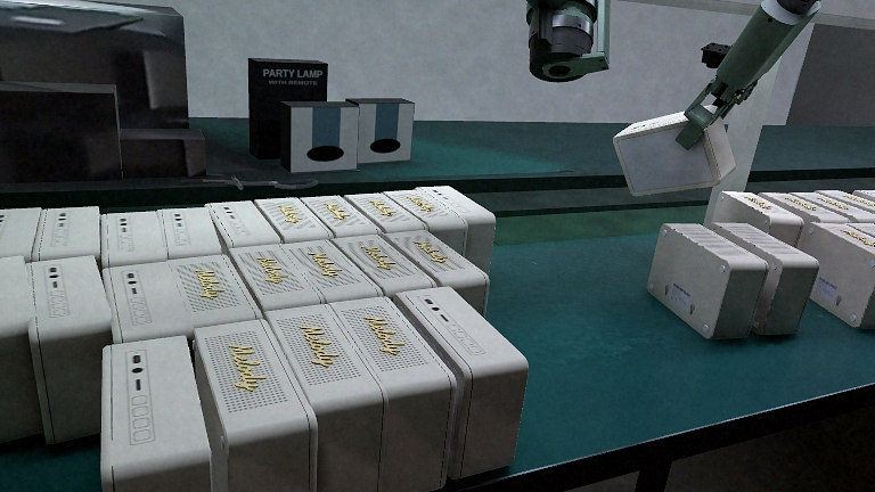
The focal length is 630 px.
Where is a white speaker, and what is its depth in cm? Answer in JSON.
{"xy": [661, 171], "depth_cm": 89.2}
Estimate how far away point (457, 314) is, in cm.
51.7
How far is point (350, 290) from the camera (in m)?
0.541
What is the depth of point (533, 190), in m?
1.404
